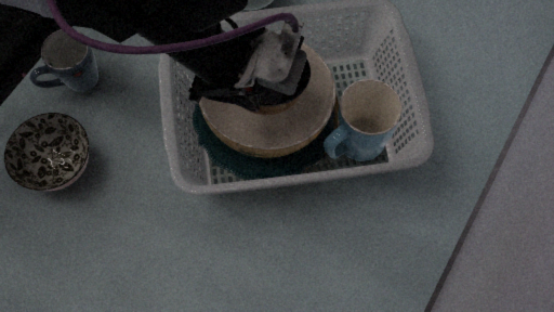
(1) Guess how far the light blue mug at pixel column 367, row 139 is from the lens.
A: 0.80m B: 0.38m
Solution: A
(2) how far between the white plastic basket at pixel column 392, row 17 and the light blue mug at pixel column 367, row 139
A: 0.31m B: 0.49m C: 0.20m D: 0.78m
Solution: C
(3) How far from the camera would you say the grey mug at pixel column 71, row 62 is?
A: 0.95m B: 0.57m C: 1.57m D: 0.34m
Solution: A
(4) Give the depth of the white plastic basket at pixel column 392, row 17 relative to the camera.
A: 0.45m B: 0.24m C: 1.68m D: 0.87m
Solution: D
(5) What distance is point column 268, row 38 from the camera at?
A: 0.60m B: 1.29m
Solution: A
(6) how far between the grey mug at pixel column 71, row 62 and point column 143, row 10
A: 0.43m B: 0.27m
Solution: A
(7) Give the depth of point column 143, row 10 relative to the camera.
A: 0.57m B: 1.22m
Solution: A
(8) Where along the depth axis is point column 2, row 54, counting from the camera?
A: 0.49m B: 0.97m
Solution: B
